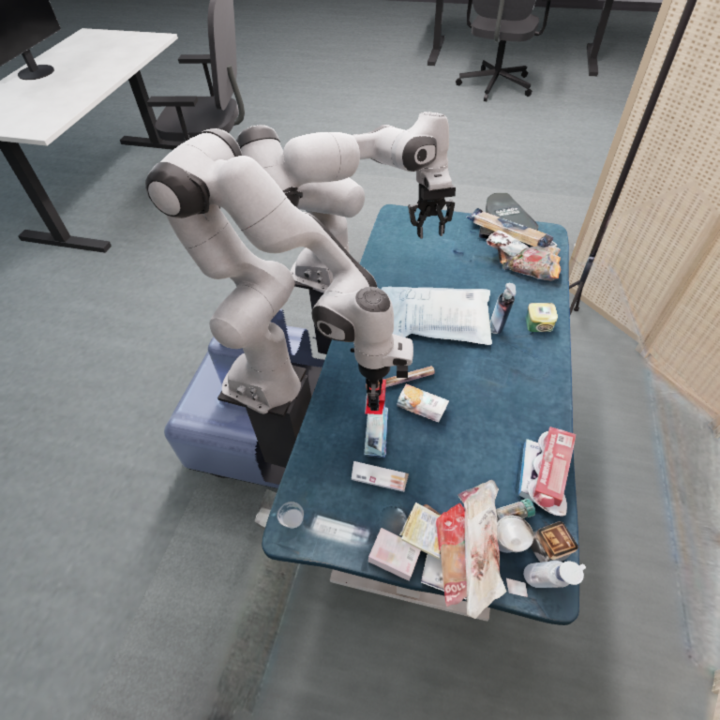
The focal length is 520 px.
- Report the depth value at the long brown package located at (513, 228). Answer in a sentence.
- Relative to the camera, the long brown package located at (513, 228) sits at a depth of 1.84 metres.
- How far into the scene is point (300, 500), counting from the camera? Answer in a sentence.
- From where the picture was taken, point (300, 500) is about 1.26 metres away.
- More than 4 metres between the camera and the colourful snack bag located at (537, 262)? Write 1 for yes and 0 for no.
- 0
- How much distance separates the camera from the white plastic package located at (472, 322)? Answer in a sentence.
- The distance from the camera to the white plastic package located at (472, 322) is 1.56 metres.
- what's the real distance the colourful snack bag located at (537, 262) to the long brown package located at (513, 228)
Answer in a sentence.
- The estimated distance from the long brown package located at (513, 228) to the colourful snack bag located at (537, 262) is 0.19 metres.
- Which is closer to where the photo was taken from, point (451, 202) or point (670, 323)? Answer in a sentence.
- Measured from the camera, the closer of point (451, 202) and point (670, 323) is point (451, 202).
- how much behind the red food package located at (455, 581) is point (446, 496)
Answer in a sentence.
- Depth-wise, point (446, 496) exceeds the red food package located at (455, 581) by 0.19 metres.
